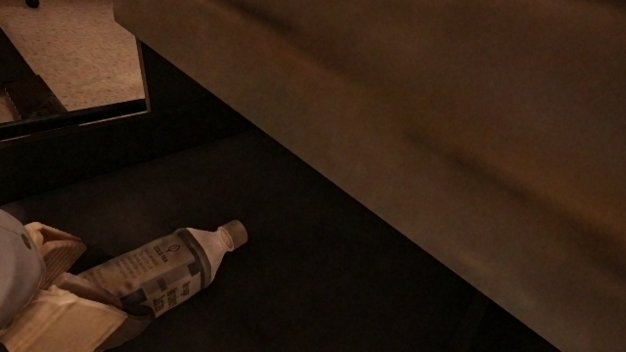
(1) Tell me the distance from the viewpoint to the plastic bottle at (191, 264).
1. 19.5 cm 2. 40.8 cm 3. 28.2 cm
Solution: 3. 28.2 cm
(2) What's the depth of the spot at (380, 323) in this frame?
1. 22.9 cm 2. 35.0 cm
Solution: 2. 35.0 cm
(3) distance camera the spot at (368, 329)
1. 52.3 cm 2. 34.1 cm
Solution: 2. 34.1 cm
